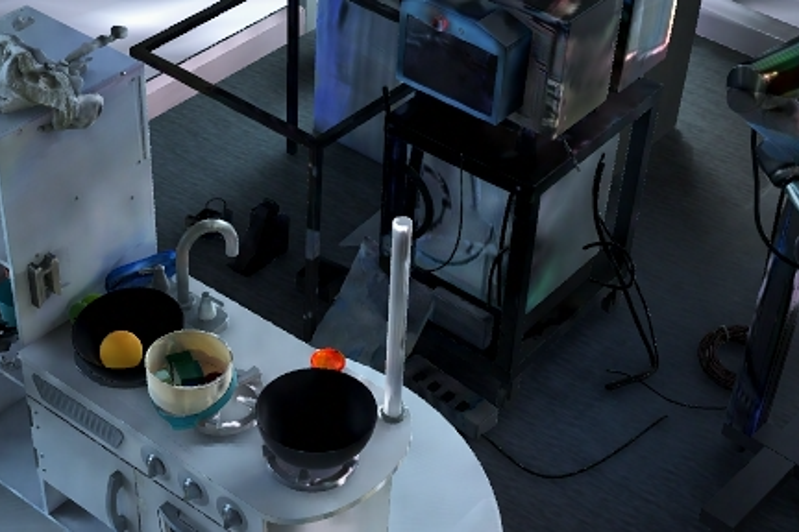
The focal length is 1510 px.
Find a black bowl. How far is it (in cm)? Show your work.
Pixel: (337, 423)
Opposite edges: (255, 419), (377, 419)
Apparent span = 377 - 255 = 122 px
Physical span: about 16.9 cm
Distance from the camera = focal length * physical span / apparent span = 1510 * 16.9 / 122 = 209.2 cm
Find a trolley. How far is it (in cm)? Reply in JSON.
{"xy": [516, 148], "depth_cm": 354.2}
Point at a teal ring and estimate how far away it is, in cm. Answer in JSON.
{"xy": [189, 422], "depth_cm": 213.8}
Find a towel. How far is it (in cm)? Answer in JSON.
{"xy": [30, 84], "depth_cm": 210.1}
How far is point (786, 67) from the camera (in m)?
2.854
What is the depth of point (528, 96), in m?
3.434
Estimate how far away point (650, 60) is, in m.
3.693
